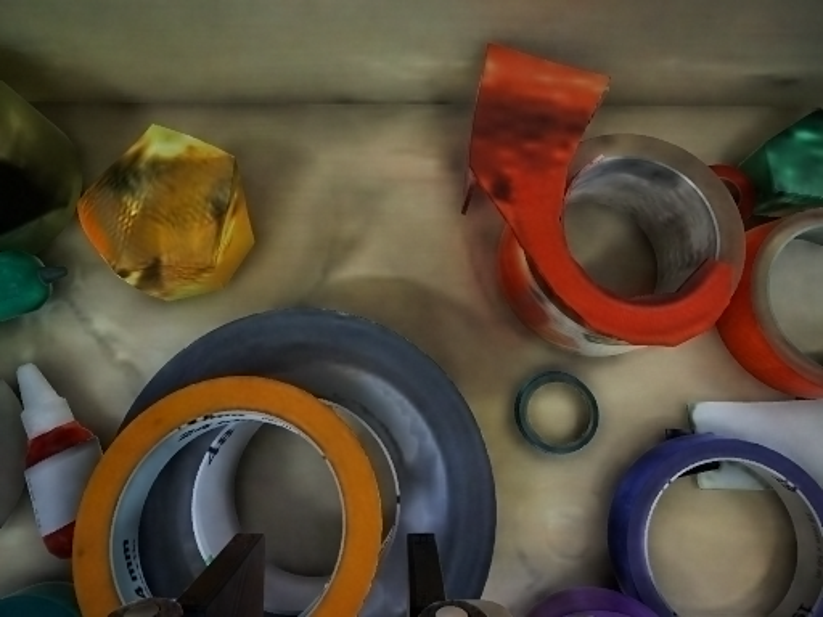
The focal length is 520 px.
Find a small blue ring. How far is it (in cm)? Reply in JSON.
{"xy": [521, 420], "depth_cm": 24.2}
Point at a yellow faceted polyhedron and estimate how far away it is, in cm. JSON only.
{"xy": [171, 204], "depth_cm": 22.1}
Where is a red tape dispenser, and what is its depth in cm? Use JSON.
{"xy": [511, 113], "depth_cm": 22.3}
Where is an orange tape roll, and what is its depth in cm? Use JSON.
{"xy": [132, 458], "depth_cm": 17.9}
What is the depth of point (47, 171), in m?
0.24
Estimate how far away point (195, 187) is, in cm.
22.4
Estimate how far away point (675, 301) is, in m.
0.21
